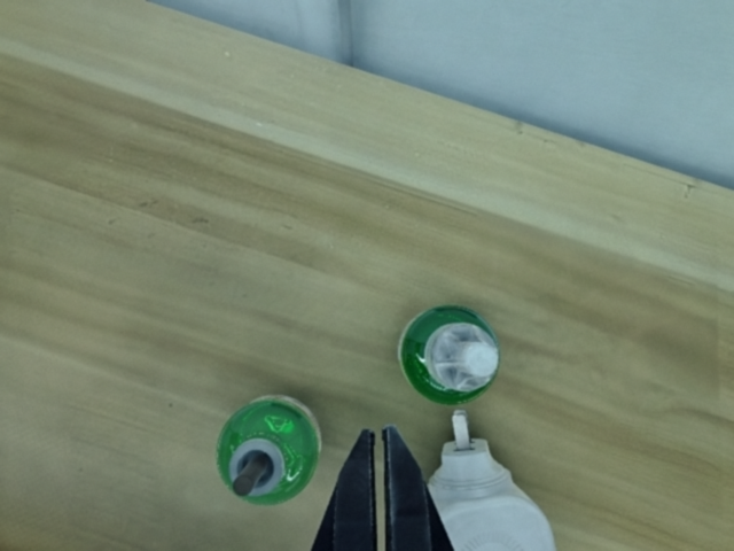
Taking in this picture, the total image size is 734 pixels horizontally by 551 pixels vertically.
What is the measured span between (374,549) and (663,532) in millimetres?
230

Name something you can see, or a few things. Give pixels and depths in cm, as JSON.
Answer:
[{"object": "green liquid bottle", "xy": [252, 466], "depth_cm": 18.5}]

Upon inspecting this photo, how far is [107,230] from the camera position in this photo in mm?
257

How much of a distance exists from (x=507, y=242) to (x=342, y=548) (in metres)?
0.202

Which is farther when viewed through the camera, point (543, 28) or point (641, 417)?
point (641, 417)

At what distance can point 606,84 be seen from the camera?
0.786ft

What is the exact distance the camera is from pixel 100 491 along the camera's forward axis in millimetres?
242

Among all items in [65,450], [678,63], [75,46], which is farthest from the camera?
[75,46]

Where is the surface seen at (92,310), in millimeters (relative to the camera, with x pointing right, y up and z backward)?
(-138, -18, -252)

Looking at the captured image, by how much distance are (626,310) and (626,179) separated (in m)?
0.070

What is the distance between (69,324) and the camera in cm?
25.1

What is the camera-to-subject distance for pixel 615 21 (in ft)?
0.659

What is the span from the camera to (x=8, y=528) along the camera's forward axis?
239 millimetres

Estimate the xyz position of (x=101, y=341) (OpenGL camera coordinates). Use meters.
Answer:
(-0.133, -0.033, -0.250)

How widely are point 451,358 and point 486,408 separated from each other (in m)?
0.071

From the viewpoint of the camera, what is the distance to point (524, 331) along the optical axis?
10.11 inches

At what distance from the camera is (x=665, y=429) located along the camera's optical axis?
0.830ft

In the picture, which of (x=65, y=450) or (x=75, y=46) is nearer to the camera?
(x=65, y=450)
